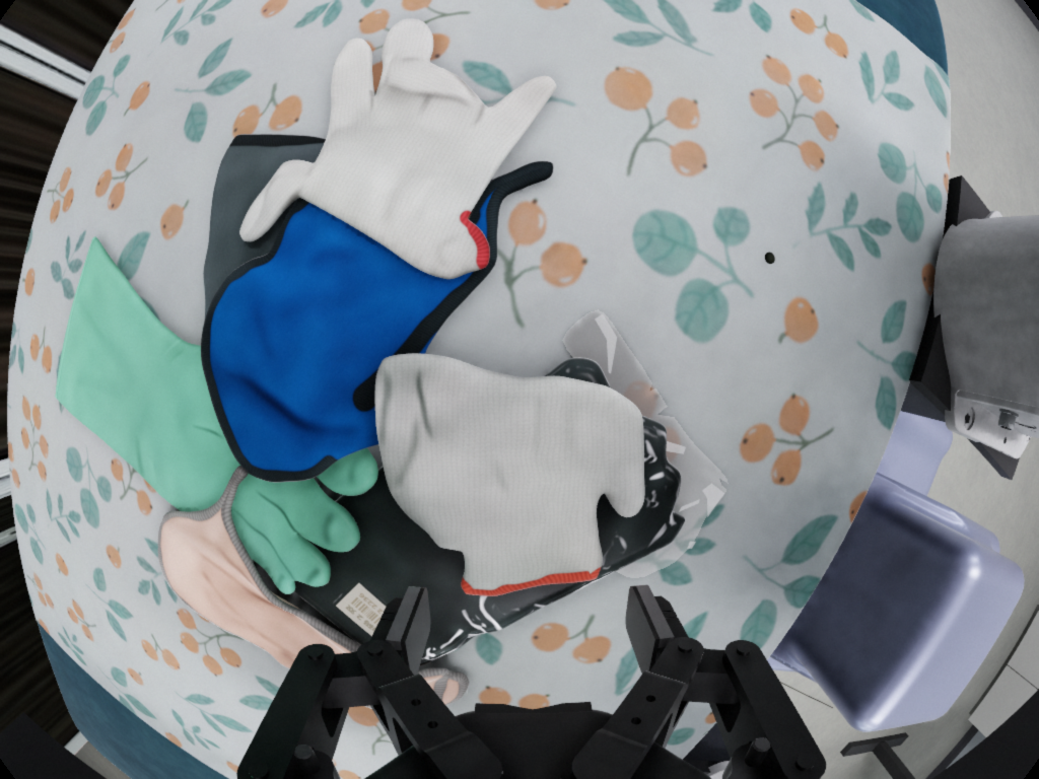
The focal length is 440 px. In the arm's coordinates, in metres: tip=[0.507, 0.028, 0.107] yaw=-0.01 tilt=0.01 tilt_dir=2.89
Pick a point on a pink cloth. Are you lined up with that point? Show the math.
Pink cloth: pixel (219, 561)
Spot straight below the gripper: (527, 563)
Offset right in the picture ~ -0.190 m
Offset up in the picture ~ -0.027 m
Picture right, in the arm's axes = (cos(yaw), sin(yaw)) = (cos(-0.01), sin(-0.01)) = (1.000, -0.010)
Picture up, in the arm's axes = (-sin(yaw), cos(yaw)) = (0.010, 1.000)
Move = offset right * picture right + offset up * picture up = -0.190 * (1.000, -0.010) + (-0.027) * (0.010, 1.000) = (-0.190, -0.025) m
New position = tip + move = (0.507, 0.028) + (-0.190, -0.025) = (0.317, 0.003) m
Distance to move = sqrt((-0.190)**2 + (-0.025)**2) = 0.192 m
Lined up (within 0.02 m)? 0.192 >= 0.02, so no
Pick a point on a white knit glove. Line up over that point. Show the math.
White knit glove: pixel (520, 449)
Spot straight below the gripper: (527, 563)
Offset right in the picture ~ -0.004 m
Offset up in the picture ~ 0.057 m
Picture right, in the arm's axes = (cos(yaw), sin(yaw)) = (cos(-0.01), sin(-0.01)) = (1.000, -0.010)
Picture up, in the arm's axes = (-sin(yaw), cos(yaw)) = (0.010, 1.000)
Move = offset right * picture right + offset up * picture up = -0.004 * (1.000, -0.010) + 0.057 * (0.010, 1.000) = (-0.003, 0.057) m
New position = tip + move = (0.507, 0.028) + (-0.003, 0.057) = (0.504, 0.085) m
Distance to move = sqrt((-0.003)**2 + 0.057**2) = 0.057 m
Lined up before moving (within 0.02 m)? 0.057 >= 0.02, so no
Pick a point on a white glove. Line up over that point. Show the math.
White glove: pixel (401, 155)
Spot straight below the gripper: (527, 563)
Offset right in the picture ~ -0.061 m
Offset up in the picture ~ 0.195 m
Picture right, in the arm's axes = (cos(yaw), sin(yaw)) = (cos(-0.01), sin(-0.01)) = (1.000, -0.010)
Picture up, in the arm's axes = (-sin(yaw), cos(yaw)) = (0.010, 1.000)
Move = offset right * picture right + offset up * picture up = -0.061 * (1.000, -0.010) + 0.195 * (0.010, 1.000) = (-0.059, 0.196) m
New position = tip + move = (0.507, 0.028) + (-0.059, 0.196) = (0.448, 0.224) m
Distance to move = sqrt((-0.059)**2 + 0.196**2) = 0.205 m
Lined up before moving (within 0.02 m)? 0.205 >= 0.02, so no
